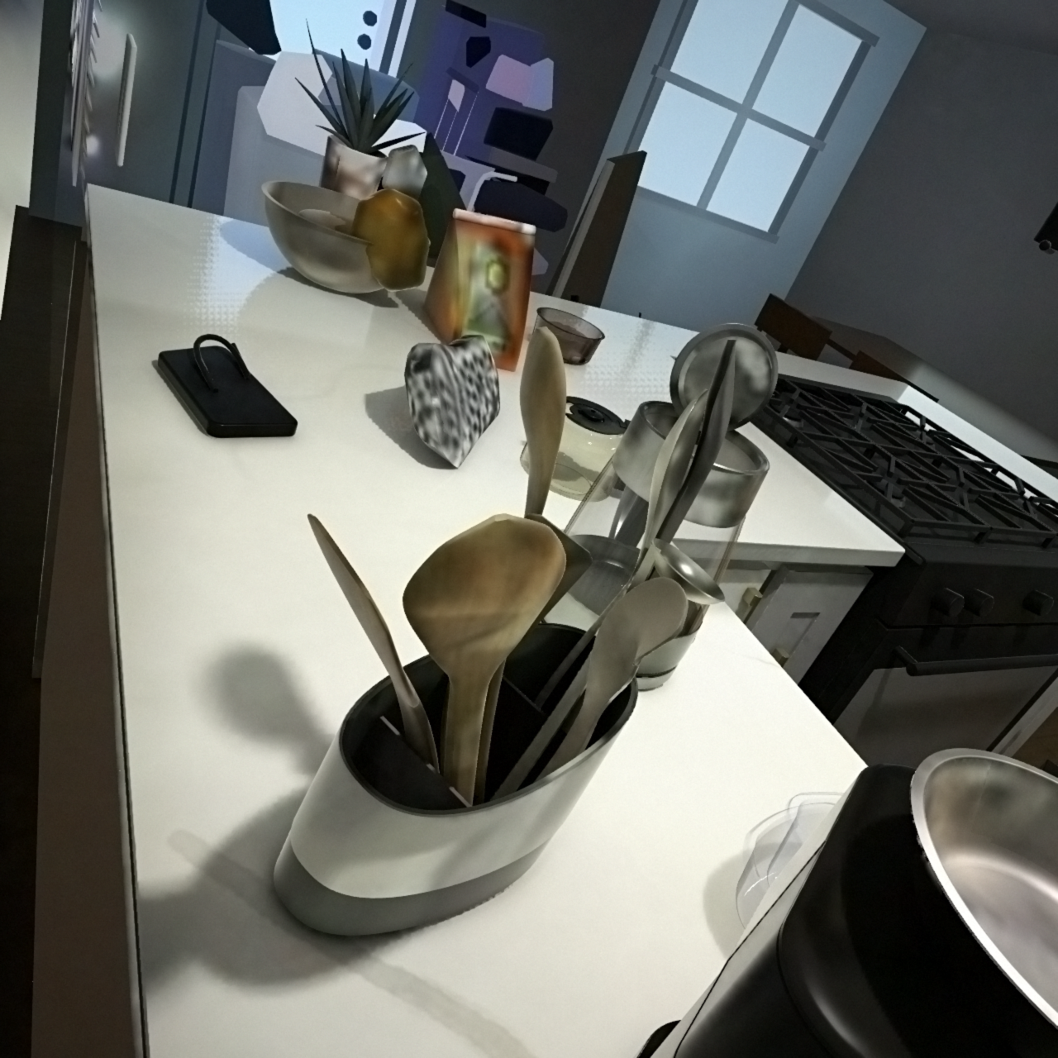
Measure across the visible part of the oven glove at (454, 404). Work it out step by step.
True size ≈ 14.3 cm
Edges: (446, 344), (463, 460)
Size in the image = √((463 - 446)² + (460 - 344)²) = 117 px
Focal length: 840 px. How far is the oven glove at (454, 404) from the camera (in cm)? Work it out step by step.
Distance from the camera = focal length × true size / size in the image = 840 × 14.3 / 117 = 102.7 cm
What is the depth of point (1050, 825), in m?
0.319
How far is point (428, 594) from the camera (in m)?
0.311
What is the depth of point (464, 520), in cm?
90.7
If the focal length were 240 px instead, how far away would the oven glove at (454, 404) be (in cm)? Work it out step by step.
Distance from the camera = focal length × true size / size in the image = 240 × 14.3 / 117 = 29.3 cm
